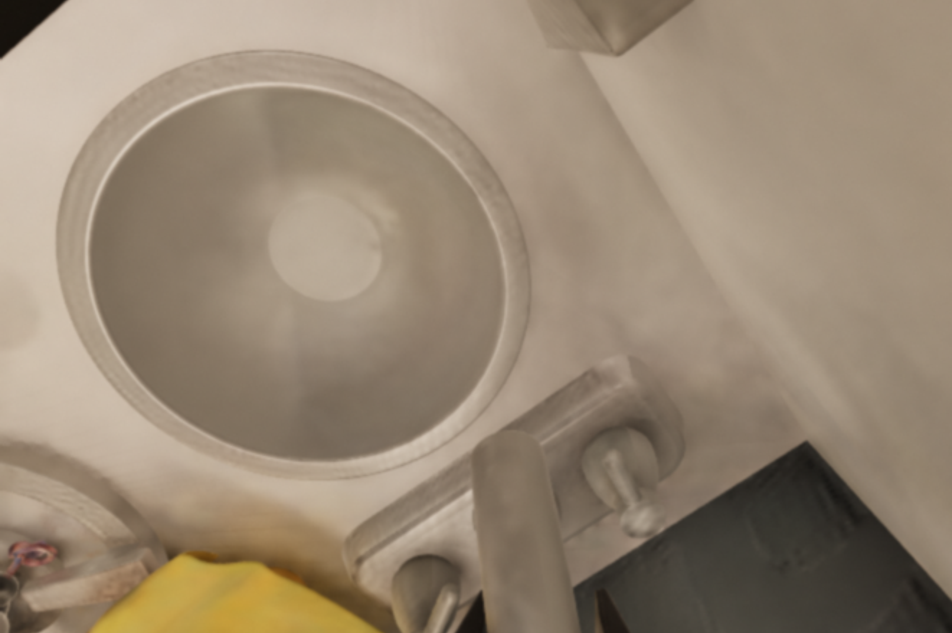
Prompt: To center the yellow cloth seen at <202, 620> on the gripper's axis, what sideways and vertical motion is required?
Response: Left 13.5 cm and down 5.0 cm.

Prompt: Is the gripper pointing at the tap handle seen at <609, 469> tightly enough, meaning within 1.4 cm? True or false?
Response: False.

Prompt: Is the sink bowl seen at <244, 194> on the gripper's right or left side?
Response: Left.

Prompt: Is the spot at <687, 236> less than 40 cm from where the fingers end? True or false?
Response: True.

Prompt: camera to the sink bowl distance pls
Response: 27.4 cm.

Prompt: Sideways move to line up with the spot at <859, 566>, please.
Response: Right 11.8 cm.

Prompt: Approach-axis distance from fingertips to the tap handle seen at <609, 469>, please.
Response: 5.8 cm.

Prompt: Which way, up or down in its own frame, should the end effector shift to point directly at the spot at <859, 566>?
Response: Down.

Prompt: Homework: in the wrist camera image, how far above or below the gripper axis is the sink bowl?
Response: Up 11.7 cm.

